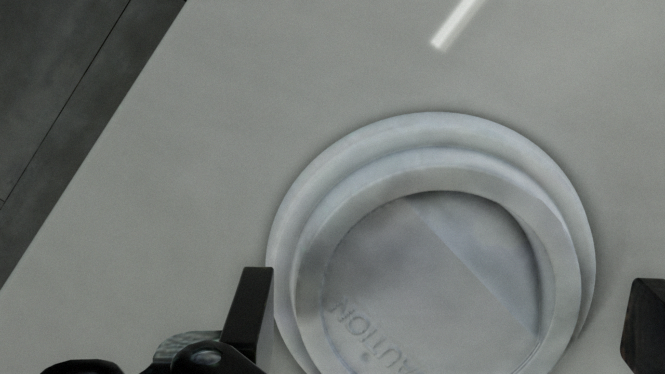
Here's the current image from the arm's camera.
For the TCP to aim directly at pixel (635, 222), the required in-plane correction is six centimetres to the right and one centimetre up.
Looking through the wrist camera, the vertical separation between the gripper's forward line and pixel (456, 121) is four centimetres up.
For pointing at pixel (659, 121), the required shift in the wrist image is up.
